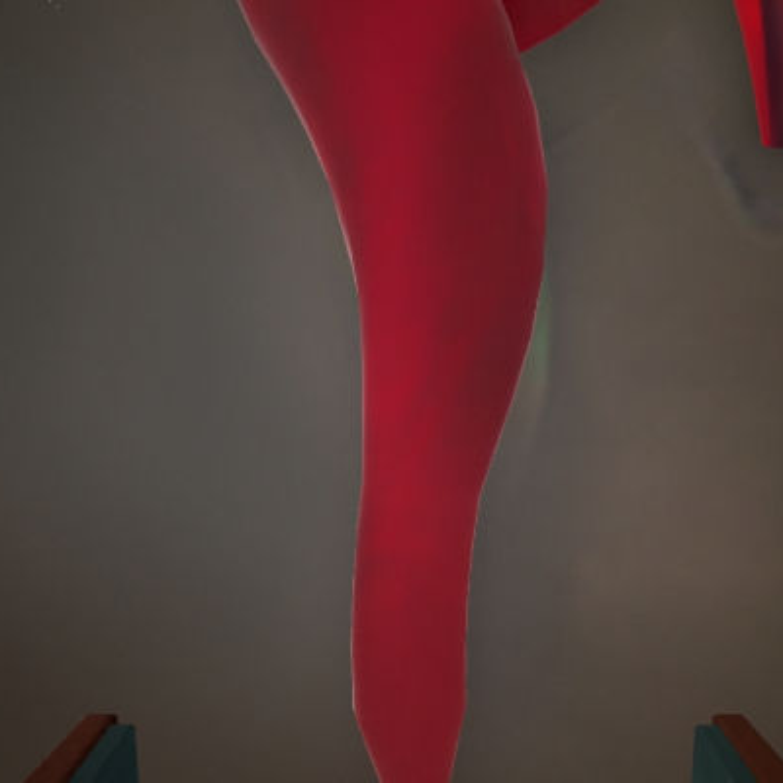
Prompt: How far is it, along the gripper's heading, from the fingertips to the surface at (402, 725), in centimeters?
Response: About 11.3 centimeters

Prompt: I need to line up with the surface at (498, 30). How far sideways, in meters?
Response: Right: 0.023 meters

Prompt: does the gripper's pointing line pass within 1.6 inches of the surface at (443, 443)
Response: Yes

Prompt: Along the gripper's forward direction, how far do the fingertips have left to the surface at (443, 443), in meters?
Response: About 0.111 meters

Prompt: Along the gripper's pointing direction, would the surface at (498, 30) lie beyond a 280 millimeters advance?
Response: No

